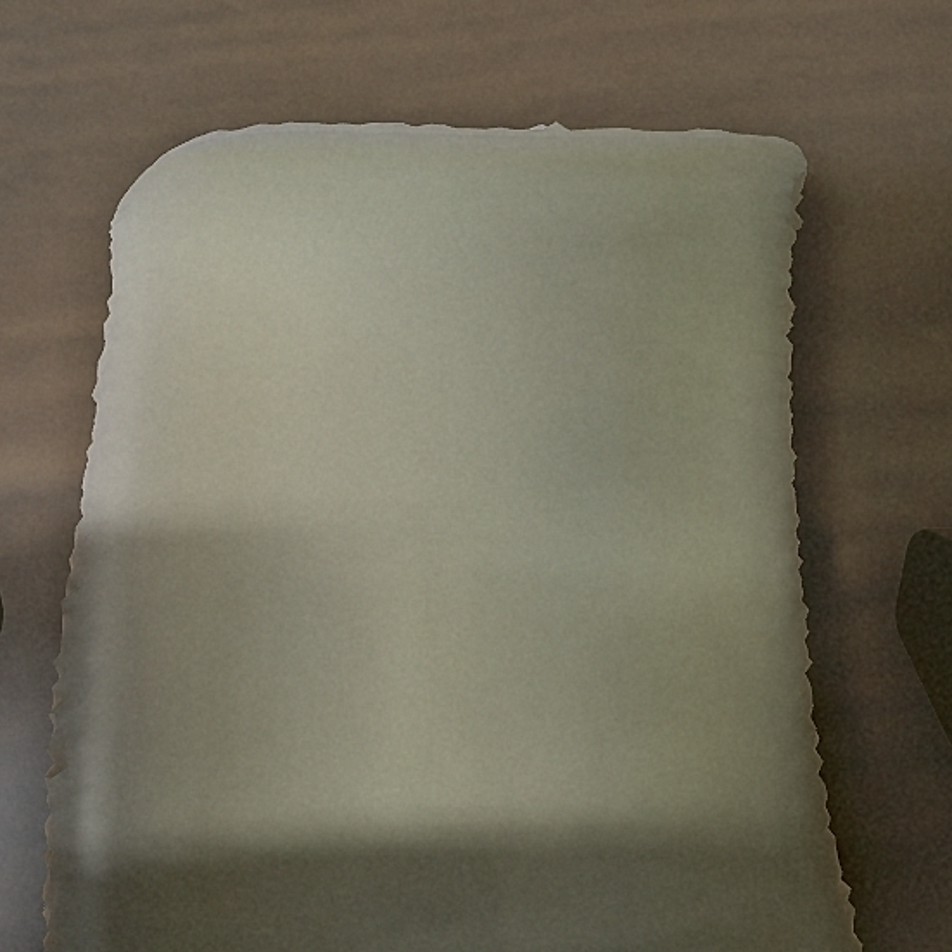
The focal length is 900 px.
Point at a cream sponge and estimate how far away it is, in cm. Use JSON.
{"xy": [505, 565], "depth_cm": 8.7}
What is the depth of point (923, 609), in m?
0.081
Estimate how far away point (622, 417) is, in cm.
9.0
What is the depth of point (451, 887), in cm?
8.2
